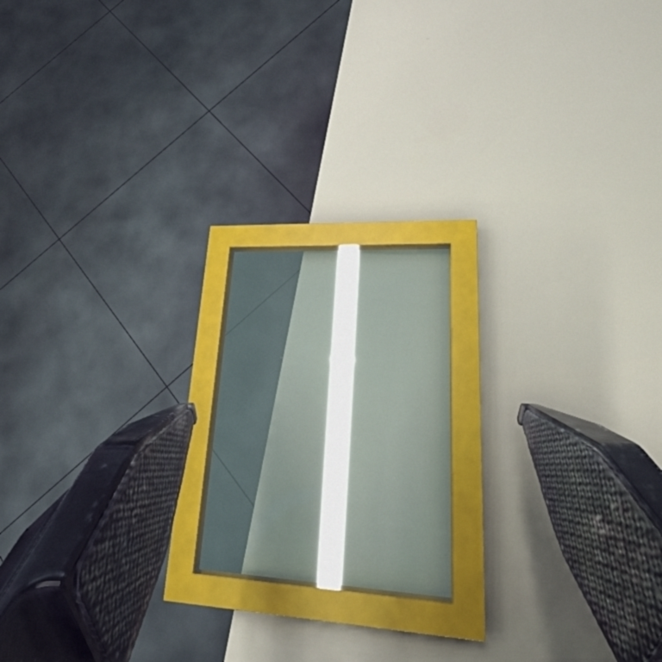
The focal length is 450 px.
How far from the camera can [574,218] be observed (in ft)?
0.519

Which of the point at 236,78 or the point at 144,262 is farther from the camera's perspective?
the point at 236,78

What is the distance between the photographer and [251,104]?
3.652 ft

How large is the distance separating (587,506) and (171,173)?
118.9cm

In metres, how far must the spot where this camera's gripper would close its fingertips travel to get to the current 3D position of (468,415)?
0.050

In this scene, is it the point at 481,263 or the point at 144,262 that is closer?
the point at 481,263

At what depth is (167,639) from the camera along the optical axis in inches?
33.65

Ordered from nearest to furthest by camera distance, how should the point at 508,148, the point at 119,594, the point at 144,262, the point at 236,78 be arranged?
the point at 119,594 → the point at 508,148 → the point at 144,262 → the point at 236,78

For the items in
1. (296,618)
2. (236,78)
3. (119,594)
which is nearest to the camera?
(119,594)

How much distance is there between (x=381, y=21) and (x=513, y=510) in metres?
0.198

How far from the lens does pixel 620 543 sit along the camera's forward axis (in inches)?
2.87

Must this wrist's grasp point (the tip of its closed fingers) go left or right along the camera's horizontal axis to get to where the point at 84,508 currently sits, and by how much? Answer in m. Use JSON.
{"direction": "left", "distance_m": 0.044}

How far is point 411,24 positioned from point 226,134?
3.364ft

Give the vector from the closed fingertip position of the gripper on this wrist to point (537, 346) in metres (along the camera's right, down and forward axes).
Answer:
(0.062, -0.014, 0.040)

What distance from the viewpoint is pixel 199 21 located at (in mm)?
1204

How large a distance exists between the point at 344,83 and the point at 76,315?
105.7 cm

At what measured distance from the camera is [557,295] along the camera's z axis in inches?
6.03

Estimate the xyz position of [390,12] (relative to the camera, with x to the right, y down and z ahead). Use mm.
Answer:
(25, -136, 192)

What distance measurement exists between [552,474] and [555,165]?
0.393ft

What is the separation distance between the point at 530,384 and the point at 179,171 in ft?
3.695

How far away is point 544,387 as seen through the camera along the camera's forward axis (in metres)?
0.147

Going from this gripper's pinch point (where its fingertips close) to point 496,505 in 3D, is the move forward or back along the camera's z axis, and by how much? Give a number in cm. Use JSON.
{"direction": "forward", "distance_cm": 3.1}

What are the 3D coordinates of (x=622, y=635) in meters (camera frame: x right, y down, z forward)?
(0.047, 0.049, 0.072)

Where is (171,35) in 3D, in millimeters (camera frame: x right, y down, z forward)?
(-428, -795, 1208)

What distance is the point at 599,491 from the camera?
78 mm

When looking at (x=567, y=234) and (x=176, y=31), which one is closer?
(x=567, y=234)

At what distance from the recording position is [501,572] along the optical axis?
137 mm
